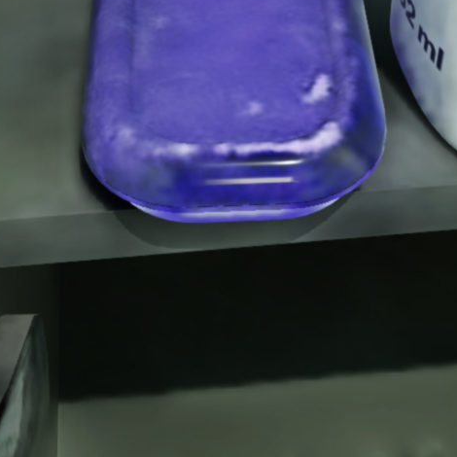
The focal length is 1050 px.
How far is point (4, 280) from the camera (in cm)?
36.3
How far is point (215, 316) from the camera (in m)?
0.522
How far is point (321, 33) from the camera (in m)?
0.251
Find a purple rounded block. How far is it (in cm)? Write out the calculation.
Location: (179, 121)
Edges: (86, 59), (373, 53)
Apparent size = √((373 - 86)² + (59 - 53)²) = 287 px
Real size ≈ 6.7 cm
Distance from the camera = focal length × real size / apparent size = 1050 × 6.7 / 287 = 24.5 cm
